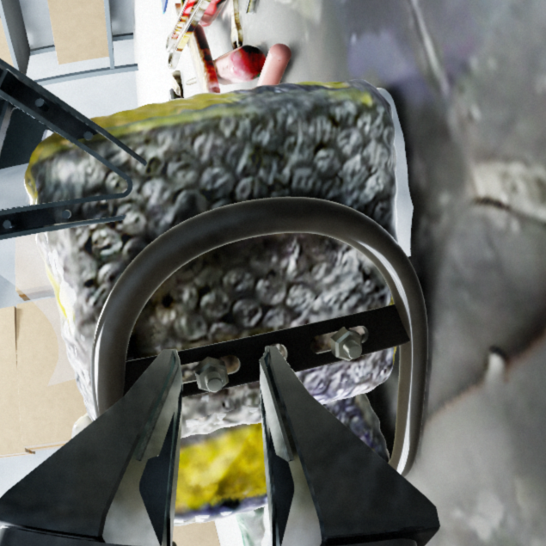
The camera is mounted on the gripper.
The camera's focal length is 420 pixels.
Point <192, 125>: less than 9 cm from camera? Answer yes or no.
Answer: no
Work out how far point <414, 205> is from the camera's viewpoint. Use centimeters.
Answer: 16.3 cm
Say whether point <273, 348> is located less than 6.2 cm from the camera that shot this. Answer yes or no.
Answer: no
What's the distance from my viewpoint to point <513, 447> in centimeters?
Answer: 12.0 cm
